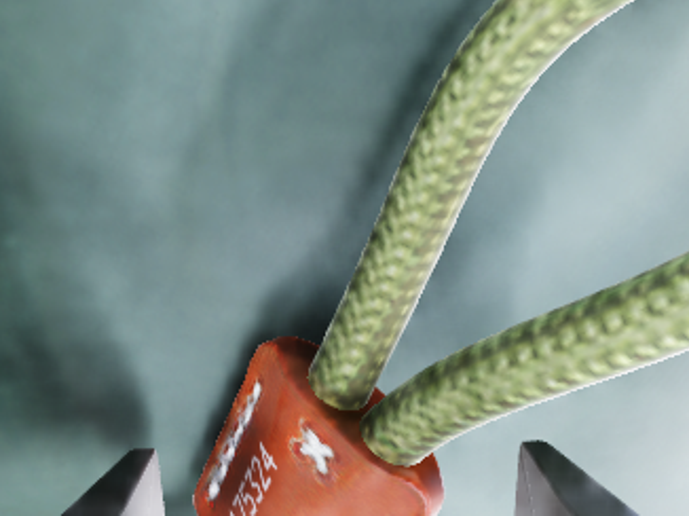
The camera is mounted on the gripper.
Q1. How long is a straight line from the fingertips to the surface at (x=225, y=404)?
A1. My estimate: 0.7 inches.

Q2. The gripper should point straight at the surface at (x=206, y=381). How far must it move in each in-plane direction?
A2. Needs 0.6 inches to the left and 0.4 inches up to point at the surface at (x=206, y=381).

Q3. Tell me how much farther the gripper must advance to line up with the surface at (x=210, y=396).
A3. Roughly 0.2 inches.

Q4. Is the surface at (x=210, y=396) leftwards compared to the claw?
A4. yes

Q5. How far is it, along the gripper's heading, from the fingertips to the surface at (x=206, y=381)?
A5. 0.2 inches from the fingertips.

